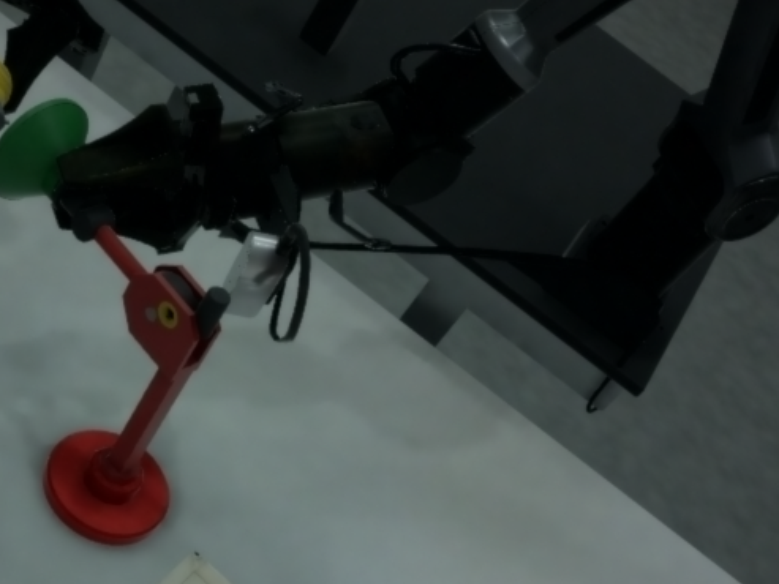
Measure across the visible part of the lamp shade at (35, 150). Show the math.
Real span: about 7.5 cm
Edge pixels: (7, 200), (66, 98)
Apparent span = sqrt((66 - 7)^2 + (200 - 98)^2) = 118 px
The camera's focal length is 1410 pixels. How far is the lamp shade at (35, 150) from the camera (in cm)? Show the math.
Distance from the camera = focal length * real span / apparent span = 1410 * 7.5 / 118 = 89.6 cm
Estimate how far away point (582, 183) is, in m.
1.285
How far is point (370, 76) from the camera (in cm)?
125.1
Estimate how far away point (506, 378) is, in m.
2.415
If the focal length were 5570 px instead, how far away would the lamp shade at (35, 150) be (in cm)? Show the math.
Distance from the camera = focal length * real span / apparent span = 5570 * 7.5 / 118 = 354.0 cm
